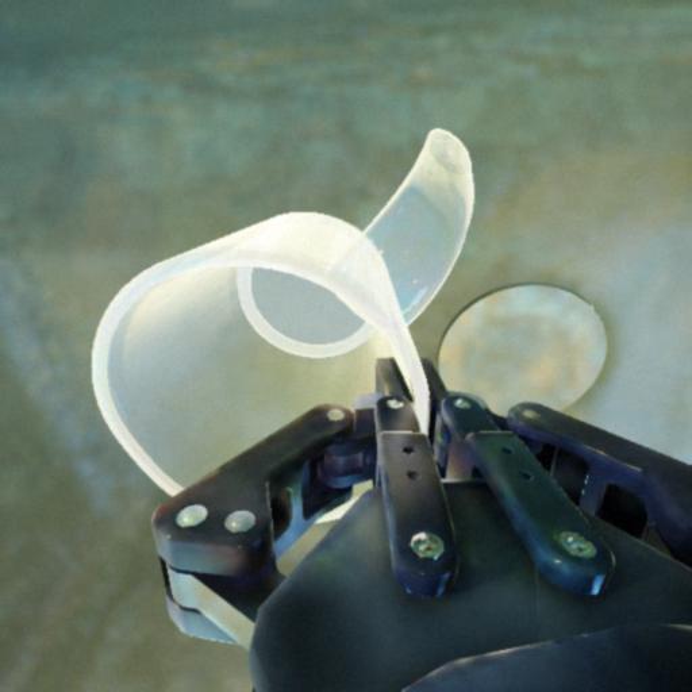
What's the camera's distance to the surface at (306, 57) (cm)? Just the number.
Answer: 21.2
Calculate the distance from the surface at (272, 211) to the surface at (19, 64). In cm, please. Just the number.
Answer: 14.5
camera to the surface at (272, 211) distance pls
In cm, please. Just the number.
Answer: 26.1
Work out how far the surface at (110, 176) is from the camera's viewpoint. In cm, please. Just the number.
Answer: 25.8
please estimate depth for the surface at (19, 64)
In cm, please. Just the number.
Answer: 21.8
